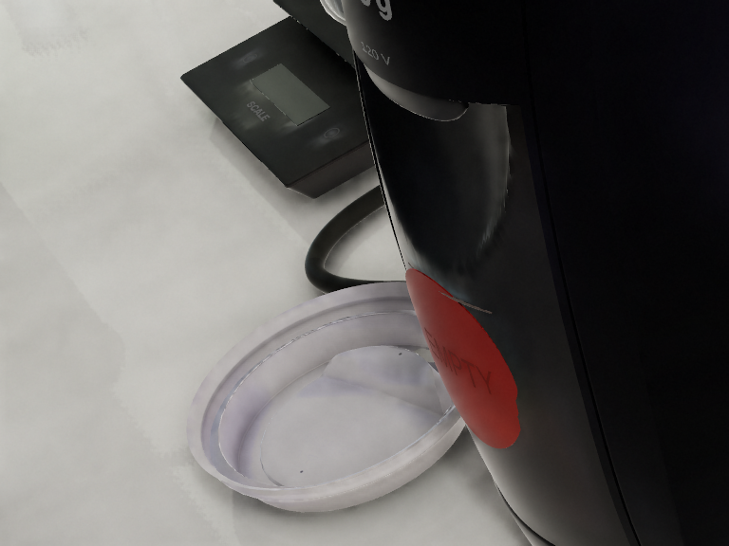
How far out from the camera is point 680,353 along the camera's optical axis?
17.85 inches

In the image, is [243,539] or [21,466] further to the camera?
[21,466]

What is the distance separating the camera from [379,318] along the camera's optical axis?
2.100 ft

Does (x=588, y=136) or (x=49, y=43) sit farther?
(x=49, y=43)

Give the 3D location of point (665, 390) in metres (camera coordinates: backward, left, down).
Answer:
(-0.456, -0.067, 0.026)

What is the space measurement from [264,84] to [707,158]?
368 millimetres

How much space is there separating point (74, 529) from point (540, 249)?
23.4 cm

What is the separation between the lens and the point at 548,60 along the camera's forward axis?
419mm

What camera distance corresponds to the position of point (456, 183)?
47.4 centimetres

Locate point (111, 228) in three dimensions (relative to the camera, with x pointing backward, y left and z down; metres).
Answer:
(-0.768, 0.095, -0.017)

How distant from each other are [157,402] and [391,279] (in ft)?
0.284

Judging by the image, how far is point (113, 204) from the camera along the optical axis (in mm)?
783

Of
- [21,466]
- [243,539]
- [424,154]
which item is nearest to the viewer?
[424,154]

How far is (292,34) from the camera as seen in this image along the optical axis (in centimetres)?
80.8

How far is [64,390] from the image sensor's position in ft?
2.266

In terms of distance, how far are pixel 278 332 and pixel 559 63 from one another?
0.245 metres

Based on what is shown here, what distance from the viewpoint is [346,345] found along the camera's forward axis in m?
0.647
